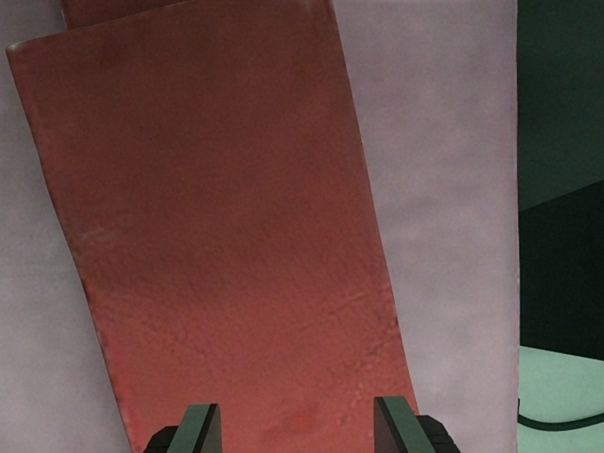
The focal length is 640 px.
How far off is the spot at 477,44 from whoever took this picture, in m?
The spot at 477,44 sits about 0.358 metres away.

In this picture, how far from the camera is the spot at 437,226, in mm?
345 millimetres from the camera.

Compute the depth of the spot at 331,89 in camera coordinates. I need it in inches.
Approximately 9.2 inches.

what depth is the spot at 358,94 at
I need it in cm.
The depth is 35.2 centimetres.

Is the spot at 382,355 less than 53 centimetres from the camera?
yes

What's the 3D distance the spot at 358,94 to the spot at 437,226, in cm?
Looks like 8.5 centimetres.

